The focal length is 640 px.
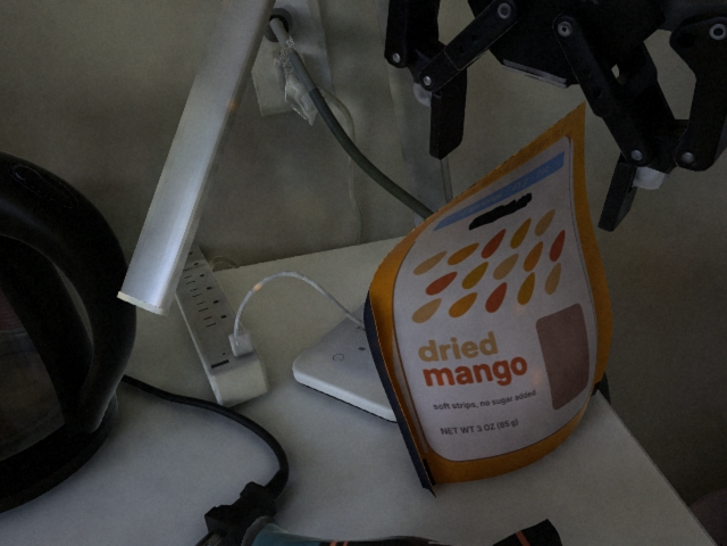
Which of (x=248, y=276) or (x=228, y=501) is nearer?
(x=228, y=501)

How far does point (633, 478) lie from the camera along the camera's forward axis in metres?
0.362

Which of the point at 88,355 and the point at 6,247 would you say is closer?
the point at 6,247

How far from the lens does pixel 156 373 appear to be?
0.512m

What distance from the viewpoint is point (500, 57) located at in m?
0.273

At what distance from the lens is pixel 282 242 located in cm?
67.0

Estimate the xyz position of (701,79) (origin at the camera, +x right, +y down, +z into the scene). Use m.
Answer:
(0.115, -0.066, 0.223)

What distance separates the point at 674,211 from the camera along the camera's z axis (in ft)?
2.363

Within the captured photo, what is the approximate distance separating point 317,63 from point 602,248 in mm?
378

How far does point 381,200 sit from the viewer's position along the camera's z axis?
664mm

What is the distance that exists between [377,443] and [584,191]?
0.198 meters

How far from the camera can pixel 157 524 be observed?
37.5 centimetres

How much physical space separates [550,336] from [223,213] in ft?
1.258

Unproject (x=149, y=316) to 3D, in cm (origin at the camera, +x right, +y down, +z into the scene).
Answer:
(-20.0, 4.1, 59.6)

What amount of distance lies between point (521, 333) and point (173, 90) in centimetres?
39.8

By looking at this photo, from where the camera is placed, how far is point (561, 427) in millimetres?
386
